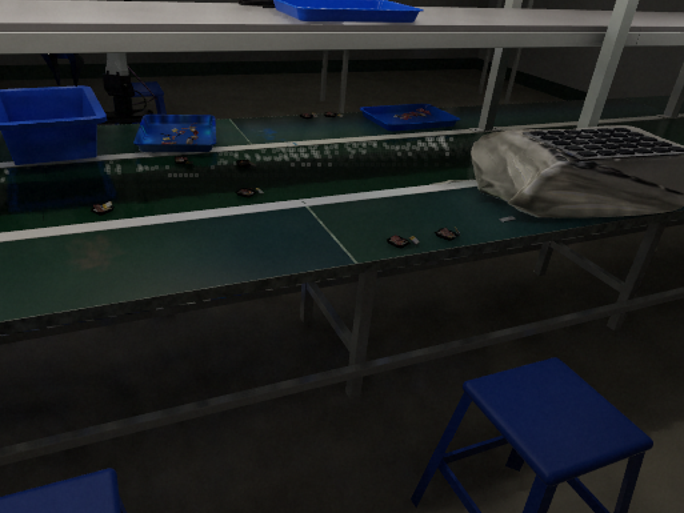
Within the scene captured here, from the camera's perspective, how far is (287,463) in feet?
5.142

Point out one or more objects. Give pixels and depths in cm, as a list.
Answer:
- blue tray (403,13): 129.1 cm
- deep blue bin (54,113): 170.2 cm

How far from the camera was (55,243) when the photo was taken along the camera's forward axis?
1100 mm

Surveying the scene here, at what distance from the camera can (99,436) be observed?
140.6 centimetres

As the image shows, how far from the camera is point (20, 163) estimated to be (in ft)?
4.703

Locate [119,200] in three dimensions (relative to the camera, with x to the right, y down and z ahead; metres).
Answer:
(-0.558, -0.139, 1.305)

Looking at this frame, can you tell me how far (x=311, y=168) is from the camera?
5.237ft

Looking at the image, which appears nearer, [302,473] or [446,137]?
[302,473]

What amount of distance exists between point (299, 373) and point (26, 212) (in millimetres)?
1041

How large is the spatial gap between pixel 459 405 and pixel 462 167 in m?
0.766

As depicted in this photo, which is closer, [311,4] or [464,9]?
[311,4]

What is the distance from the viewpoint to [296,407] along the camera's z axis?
69.33 inches

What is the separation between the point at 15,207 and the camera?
1.229 meters

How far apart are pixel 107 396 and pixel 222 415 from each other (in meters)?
0.390

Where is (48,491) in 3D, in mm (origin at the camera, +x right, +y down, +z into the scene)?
(-516, 411, 908)

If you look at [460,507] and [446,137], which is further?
[446,137]

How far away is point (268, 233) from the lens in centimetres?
121.6

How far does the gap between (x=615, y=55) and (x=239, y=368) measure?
1526 mm
